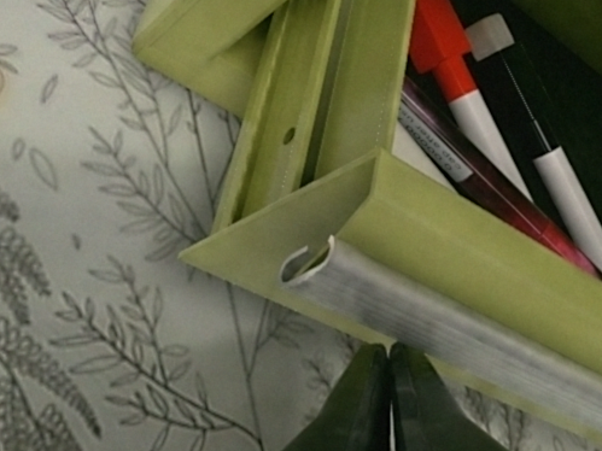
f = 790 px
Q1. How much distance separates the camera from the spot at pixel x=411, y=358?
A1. Approximately 13.4 centimeters.

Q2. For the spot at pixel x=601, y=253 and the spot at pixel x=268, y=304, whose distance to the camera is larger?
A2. The spot at pixel x=601, y=253.

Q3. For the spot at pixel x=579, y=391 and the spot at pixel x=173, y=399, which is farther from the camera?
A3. The spot at pixel x=173, y=399.

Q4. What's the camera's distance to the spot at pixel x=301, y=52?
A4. Approximately 16.4 centimeters.

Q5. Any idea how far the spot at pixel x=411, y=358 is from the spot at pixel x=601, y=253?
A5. Approximately 11.6 centimeters.

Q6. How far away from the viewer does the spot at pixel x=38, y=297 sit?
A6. Approximately 16.0 centimeters.

